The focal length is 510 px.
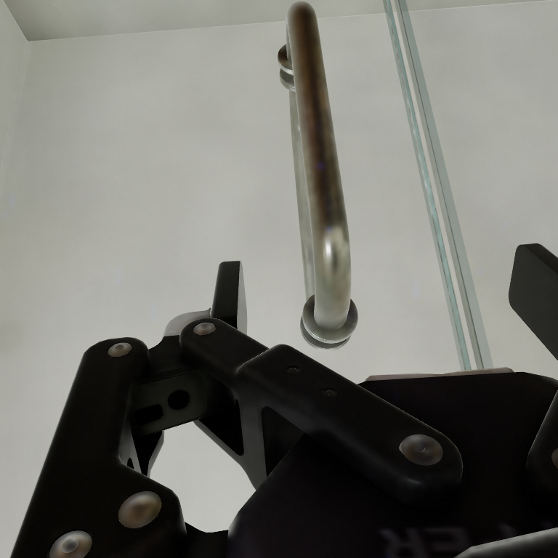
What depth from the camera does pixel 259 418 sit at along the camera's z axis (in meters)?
0.10

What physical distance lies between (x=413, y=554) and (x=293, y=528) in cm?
1.7

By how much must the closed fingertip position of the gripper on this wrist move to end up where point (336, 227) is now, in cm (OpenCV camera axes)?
(-0.3, -1.9, 7.2)

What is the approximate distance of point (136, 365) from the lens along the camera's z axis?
10.6 centimetres

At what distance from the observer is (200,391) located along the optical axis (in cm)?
11.6

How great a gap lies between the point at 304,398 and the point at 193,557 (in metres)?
0.03

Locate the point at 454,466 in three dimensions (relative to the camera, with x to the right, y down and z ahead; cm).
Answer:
(2.5, 2.7, 7.2)

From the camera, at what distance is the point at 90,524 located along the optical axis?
7.2 centimetres

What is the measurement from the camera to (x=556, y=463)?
0.236ft

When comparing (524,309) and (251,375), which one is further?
(524,309)

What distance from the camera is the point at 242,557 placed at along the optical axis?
2.74 inches

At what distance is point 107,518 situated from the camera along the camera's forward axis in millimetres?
73

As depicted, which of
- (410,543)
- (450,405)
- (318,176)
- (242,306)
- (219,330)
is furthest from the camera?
(318,176)

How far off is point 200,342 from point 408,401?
4.6 centimetres

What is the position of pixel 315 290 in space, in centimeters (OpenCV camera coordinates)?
(1.9, 0.6, 25.8)

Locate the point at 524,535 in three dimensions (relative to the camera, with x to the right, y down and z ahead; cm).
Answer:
(2.2, 2.3, 4.5)

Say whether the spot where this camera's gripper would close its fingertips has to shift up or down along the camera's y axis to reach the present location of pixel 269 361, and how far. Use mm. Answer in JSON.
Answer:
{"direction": "down", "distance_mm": 22}

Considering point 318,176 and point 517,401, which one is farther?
point 318,176

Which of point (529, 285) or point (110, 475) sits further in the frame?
point (529, 285)

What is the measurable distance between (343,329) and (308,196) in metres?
0.08

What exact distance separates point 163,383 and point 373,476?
0.175 feet

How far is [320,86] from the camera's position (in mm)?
283

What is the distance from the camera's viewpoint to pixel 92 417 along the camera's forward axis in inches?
3.62

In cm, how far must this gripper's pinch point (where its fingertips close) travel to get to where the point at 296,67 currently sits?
16.8

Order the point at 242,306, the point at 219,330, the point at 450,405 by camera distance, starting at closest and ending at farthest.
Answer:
the point at 450,405
the point at 219,330
the point at 242,306

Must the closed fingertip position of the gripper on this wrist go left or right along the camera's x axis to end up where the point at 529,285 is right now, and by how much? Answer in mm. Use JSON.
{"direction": "right", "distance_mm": 44}
